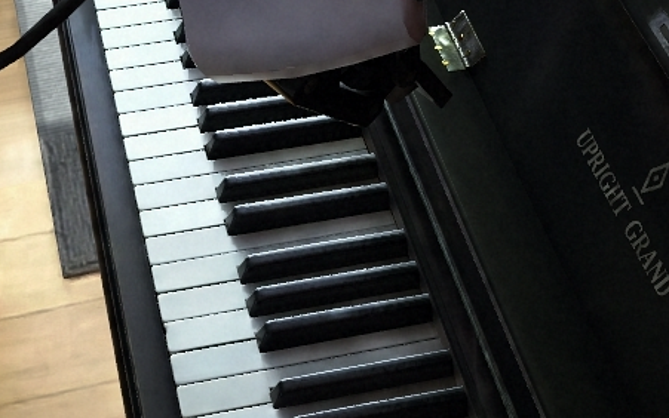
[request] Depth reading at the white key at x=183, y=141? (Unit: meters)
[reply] ~1.007 meters
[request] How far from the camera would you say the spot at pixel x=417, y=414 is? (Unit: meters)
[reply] ~0.831 meters
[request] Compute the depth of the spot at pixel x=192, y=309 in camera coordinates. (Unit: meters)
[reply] ~0.899 meters
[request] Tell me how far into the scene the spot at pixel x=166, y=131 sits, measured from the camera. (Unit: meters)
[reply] ~1.017 meters
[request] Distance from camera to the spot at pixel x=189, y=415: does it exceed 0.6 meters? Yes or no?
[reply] Yes
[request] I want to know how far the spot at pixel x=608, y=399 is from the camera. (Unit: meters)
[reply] ~0.697 meters
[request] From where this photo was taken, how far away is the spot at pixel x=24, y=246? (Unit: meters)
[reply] ~2.042 meters
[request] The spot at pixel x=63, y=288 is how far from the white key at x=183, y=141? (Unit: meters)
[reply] ~1.014 meters
